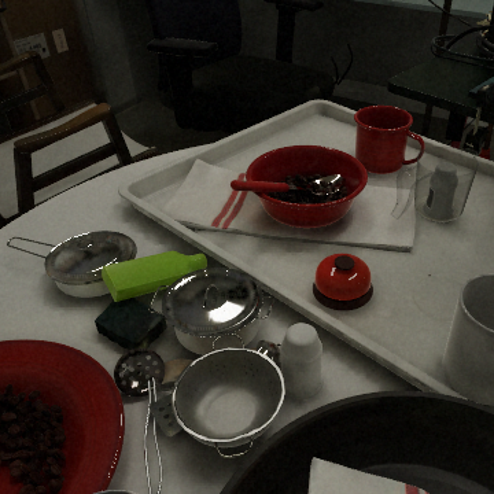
Prompt: I'd like to know the width of the orange round desk bell seen at (351, 286).
Response: 6.6 cm

Prompt: Please tell me whether the steel bowl seen at (227, 416) or the clear cup seen at (454, 190) is farther from the camera.
Response: the clear cup

Prompt: how far away is the red mug seen at (384, 139) from the camera in this shot
Response: 77.3 cm

